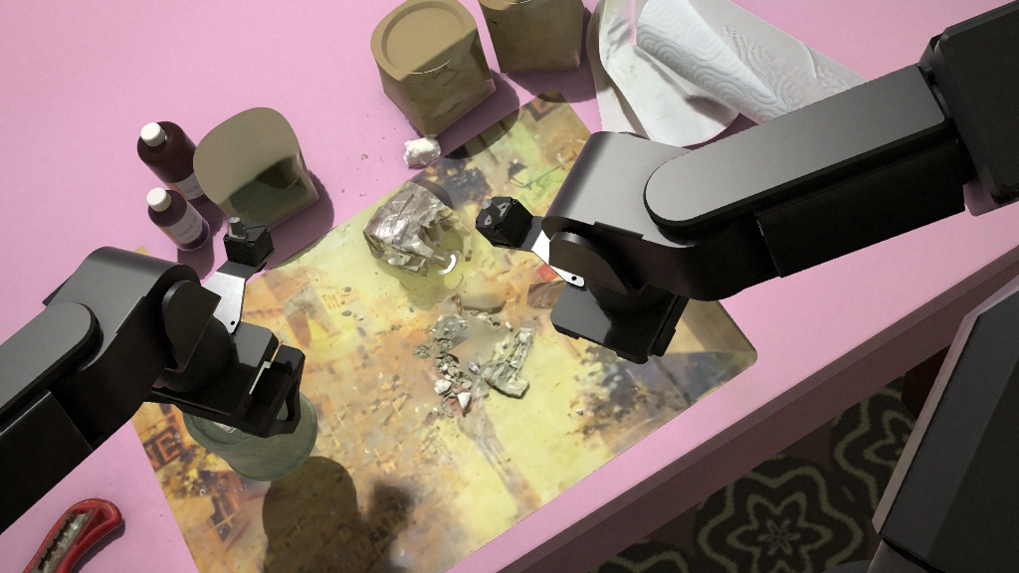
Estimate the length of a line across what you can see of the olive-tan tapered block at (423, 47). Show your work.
Real size ~ 11.4 cm
Edge pixels: (394, 9), (470, 109)
Size in pixels = sqrt((470 - 394)**2 + (109 - 9)**2) = 126 px
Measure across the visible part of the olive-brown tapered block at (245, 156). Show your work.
Real size ~ 10.6 cm
Edge pixels: (224, 121), (284, 220)
Size in pixels = sqrt((284 - 224)**2 + (220 - 121)**2) = 116 px
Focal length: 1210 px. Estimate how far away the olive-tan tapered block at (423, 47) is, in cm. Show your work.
Distance = focal length * real size / size in pixels = 1210 * 11.4 / 126 = 109.5 cm
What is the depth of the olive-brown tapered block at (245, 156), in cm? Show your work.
Distance = focal length * real size / size in pixels = 1210 * 10.6 / 116 = 110.6 cm
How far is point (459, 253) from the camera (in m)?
1.07
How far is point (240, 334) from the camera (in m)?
0.84
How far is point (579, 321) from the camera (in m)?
0.74
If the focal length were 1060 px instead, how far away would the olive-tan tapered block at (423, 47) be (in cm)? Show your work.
Distance = focal length * real size / size in pixels = 1060 * 11.4 / 126 = 95.9 cm
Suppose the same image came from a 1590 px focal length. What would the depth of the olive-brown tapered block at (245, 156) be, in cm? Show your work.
Distance = focal length * real size / size in pixels = 1590 * 10.6 / 116 = 145.3 cm
